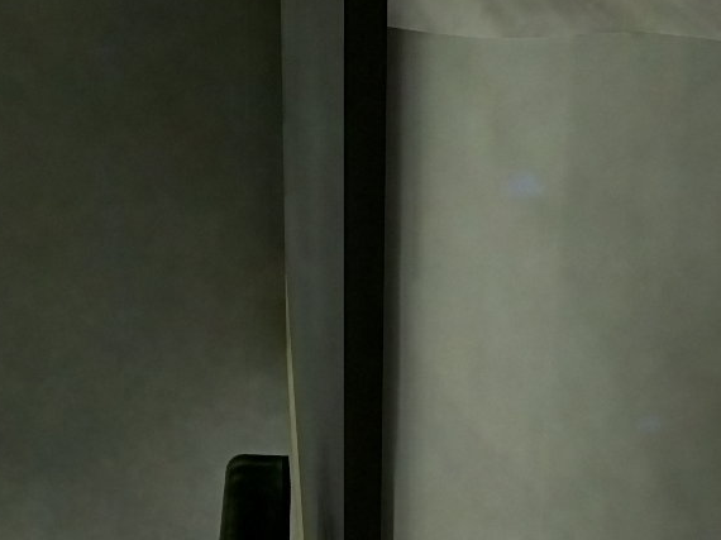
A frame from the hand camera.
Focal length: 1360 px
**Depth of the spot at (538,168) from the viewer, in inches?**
around 4.4 in

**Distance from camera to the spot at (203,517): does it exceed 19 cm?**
yes

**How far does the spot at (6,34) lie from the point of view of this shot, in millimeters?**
around 334 mm

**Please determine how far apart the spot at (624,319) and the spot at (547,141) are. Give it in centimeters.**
around 1.8 cm

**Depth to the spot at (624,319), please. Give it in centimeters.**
around 11.8 cm

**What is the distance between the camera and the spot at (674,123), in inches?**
around 4.4 in

